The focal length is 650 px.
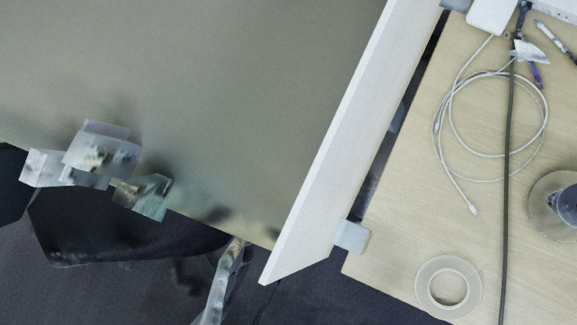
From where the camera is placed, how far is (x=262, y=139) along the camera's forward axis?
1.391m

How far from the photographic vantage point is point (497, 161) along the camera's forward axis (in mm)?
1336

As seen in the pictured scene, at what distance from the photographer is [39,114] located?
1.516 m

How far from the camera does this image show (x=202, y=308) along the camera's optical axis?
7.405 feet

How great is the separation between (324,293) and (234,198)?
2.892 ft

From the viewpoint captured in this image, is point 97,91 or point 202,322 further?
point 97,91

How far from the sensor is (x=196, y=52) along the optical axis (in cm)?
143.8

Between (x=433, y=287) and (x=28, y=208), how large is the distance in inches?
46.63

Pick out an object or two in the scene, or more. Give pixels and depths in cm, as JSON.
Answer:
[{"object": "black power cable", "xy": [506, 158], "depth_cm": 132.0}, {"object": "thin white cable", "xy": [435, 131], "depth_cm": 135.9}, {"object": "white charger cable", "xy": [475, 212], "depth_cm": 133.4}, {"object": "pen", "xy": [569, 55], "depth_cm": 130.8}]

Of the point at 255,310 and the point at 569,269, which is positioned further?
the point at 255,310

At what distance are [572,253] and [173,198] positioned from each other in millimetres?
838

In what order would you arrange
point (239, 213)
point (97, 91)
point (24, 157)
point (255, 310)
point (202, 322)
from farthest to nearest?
point (255, 310) > point (24, 157) > point (97, 91) > point (239, 213) > point (202, 322)

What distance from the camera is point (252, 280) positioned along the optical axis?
222.3cm

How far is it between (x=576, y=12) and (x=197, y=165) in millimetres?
833

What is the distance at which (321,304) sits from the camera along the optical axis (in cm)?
216.5

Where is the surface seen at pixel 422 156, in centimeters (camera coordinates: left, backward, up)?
(-28.3, -137.0, 1.3)

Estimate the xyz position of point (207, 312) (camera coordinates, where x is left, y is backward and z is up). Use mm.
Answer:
(145, -1165, -269)

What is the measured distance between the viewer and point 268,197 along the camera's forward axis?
1.379 m
